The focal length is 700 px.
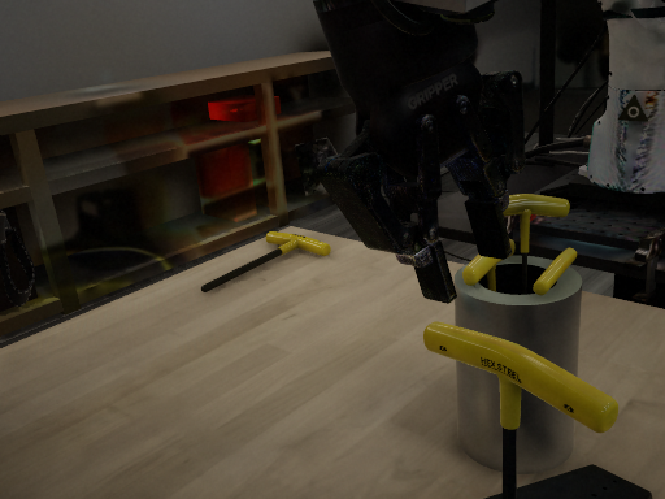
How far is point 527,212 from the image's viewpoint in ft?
1.94

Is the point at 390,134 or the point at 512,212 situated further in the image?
the point at 512,212

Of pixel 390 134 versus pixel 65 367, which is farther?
pixel 65 367

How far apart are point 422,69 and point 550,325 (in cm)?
27.8

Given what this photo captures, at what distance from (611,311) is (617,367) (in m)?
0.13

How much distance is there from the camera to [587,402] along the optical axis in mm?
360

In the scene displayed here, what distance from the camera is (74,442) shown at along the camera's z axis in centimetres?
67.8

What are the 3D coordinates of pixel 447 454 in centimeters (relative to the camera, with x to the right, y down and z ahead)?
(10.1, 17.9, 61.6)

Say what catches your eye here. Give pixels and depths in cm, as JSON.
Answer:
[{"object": "yellow handled hex key", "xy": [469, 351], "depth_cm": 41.8}]

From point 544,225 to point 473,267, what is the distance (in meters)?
0.49

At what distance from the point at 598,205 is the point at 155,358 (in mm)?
686

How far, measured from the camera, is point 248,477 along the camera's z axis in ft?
2.00

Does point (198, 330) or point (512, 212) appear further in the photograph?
point (198, 330)

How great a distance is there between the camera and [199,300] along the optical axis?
964 mm

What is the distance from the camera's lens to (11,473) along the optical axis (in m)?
0.64

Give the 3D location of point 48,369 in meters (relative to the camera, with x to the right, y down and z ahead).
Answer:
(-0.330, 0.140, 0.817)

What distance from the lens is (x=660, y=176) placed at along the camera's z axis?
977mm

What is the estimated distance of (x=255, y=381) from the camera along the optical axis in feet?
2.48
